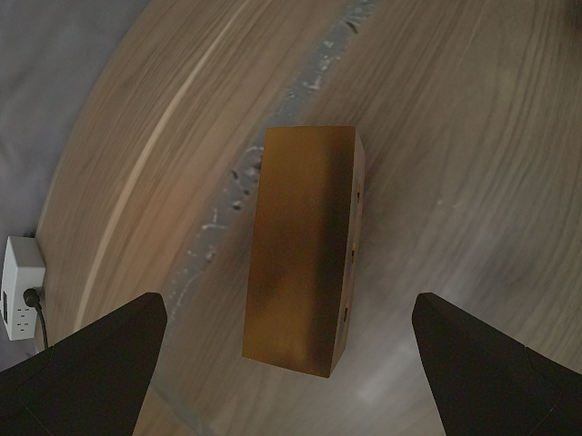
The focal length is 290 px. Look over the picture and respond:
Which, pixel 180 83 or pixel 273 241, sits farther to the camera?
pixel 180 83

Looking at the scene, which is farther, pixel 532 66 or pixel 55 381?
pixel 532 66

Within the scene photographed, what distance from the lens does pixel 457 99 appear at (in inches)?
5.19

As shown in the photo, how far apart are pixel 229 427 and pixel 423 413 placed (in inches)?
4.97

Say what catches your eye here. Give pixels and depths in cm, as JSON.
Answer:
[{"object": "white power outlet box", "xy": [24, 318], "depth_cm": 25.9}, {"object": "orange brown block", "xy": [294, 247], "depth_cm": 11.5}]

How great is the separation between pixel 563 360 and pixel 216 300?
8.34 inches

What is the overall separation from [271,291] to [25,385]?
0.312 ft

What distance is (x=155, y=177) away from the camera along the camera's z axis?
203 mm

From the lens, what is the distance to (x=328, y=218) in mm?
111

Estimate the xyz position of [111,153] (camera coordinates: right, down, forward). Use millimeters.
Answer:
(-169, -61, 231)

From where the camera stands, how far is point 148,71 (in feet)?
0.745

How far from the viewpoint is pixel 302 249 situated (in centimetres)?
11.3

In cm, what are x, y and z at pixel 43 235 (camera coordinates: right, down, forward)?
(-32.5, 2.3, 28.2)

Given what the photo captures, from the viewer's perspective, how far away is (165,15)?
0.772 ft

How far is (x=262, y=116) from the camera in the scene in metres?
0.174

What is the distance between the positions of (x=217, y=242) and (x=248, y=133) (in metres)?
0.071

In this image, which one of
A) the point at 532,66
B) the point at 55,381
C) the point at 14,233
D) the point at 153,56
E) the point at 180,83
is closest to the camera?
the point at 55,381

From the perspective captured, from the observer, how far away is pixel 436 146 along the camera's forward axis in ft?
0.442
